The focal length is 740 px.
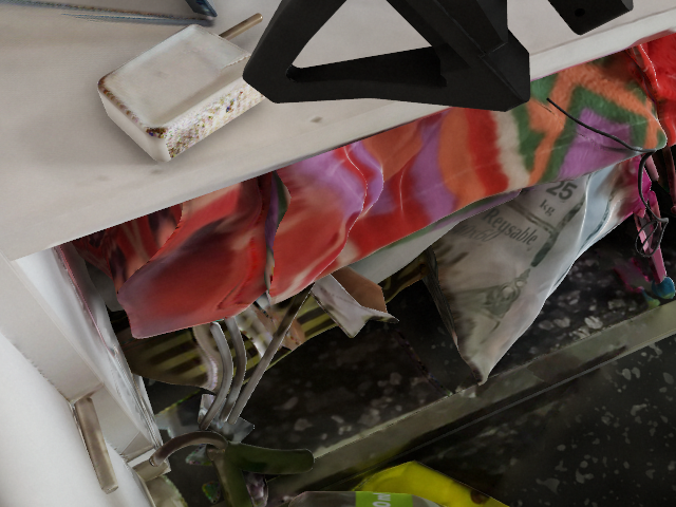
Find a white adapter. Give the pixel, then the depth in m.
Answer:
(174, 74), 0.310 m

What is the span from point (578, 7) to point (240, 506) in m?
0.49

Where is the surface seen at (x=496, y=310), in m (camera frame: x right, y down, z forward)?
(0.131, 0.047, 0.610)

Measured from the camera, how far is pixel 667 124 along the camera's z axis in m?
0.57

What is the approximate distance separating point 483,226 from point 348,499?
240 mm

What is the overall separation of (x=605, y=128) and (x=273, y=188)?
267 millimetres

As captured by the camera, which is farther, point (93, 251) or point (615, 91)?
point (615, 91)

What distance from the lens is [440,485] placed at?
2.008 feet

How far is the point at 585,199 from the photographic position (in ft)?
1.98

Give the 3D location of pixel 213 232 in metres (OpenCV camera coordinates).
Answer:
(-0.075, -0.012, 0.448)

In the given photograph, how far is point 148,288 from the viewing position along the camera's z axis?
471 mm

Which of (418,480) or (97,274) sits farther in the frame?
(418,480)

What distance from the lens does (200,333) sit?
1.899 ft

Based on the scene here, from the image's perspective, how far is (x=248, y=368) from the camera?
0.58 metres

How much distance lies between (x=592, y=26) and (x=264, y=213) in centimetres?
28.7

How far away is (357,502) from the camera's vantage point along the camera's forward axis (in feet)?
1.84

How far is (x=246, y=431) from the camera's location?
59.3 centimetres

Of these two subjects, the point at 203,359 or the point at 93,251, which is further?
the point at 203,359
